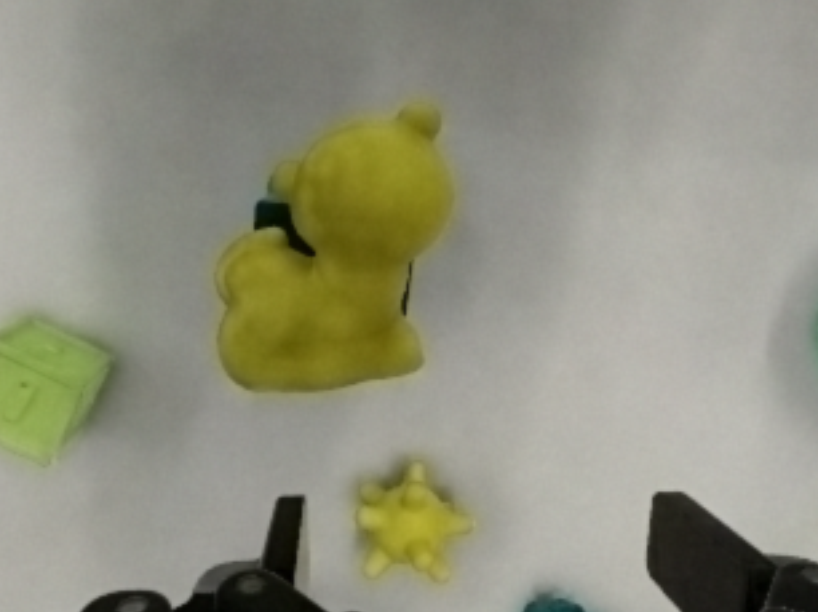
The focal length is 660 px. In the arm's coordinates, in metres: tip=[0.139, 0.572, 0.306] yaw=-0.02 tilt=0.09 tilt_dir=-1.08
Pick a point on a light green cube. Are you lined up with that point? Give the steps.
Light green cube: pixel (44, 388)
Going straight down, the gripper lands at: (380, 310)
Error right in the picture ≈ -0.179 m
Error up in the picture ≈ -0.027 m
Picture right, in the arm's axes = (cos(yaw), sin(yaw)) = (cos(-0.02), sin(-0.02)) = (1.000, -0.020)
Picture up, in the arm's axes = (-sin(yaw), cos(yaw)) = (0.020, 1.000)
Move = error right * picture right + error up * picture up = -0.179 * (1.000, -0.020) + (-0.027) * (0.020, 1.000) = (-0.180, -0.023) m
New position = tip + move = (0.139, 0.572) + (-0.180, -0.023) = (-0.041, 0.549) m
Distance to move = sqrt((-0.180)^2 + (-0.023)^2) = 0.181 m
Lined up (within 0.02 m)? 0.181 >= 0.02, so no
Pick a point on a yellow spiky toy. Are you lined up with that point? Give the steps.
Yellow spiky toy: pixel (413, 538)
Going straight down, the gripper lands at: (380, 310)
Error right in the picture ≈ 0.015 m
Error up in the picture ≈ -0.122 m
Picture right, in the arm's axes = (cos(yaw), sin(yaw)) = (cos(-0.02), sin(-0.02)) = (1.000, -0.020)
Picture up, in the arm's axes = (-sin(yaw), cos(yaw)) = (0.020, 1.000)
Move = error right * picture right + error up * picture up = 0.015 * (1.000, -0.020) + (-0.122) * (0.020, 1.000) = (0.013, -0.122) m
New position = tip + move = (0.139, 0.572) + (0.013, -0.122) = (0.152, 0.450) m
Distance to move = sqrt(0.013^2 + (-0.122)^2) = 0.123 m
Lined up (within 0.02 m)? 0.123 >= 0.02, so no
